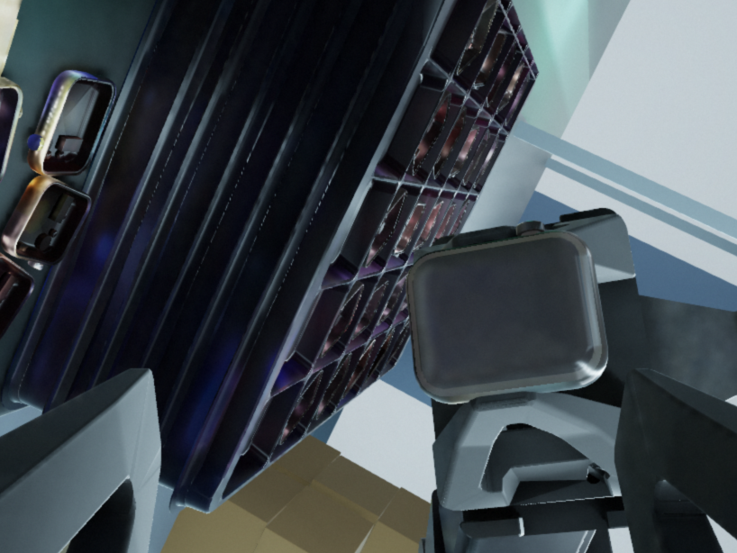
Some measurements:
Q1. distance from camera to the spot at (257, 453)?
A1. 20.2 in.

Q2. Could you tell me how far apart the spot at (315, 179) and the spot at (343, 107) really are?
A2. 1.4 in.

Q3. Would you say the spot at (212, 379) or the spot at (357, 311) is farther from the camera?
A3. The spot at (357, 311).

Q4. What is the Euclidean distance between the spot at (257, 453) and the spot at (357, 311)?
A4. 4.3 in.

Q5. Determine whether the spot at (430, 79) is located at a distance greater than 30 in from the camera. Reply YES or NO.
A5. NO.

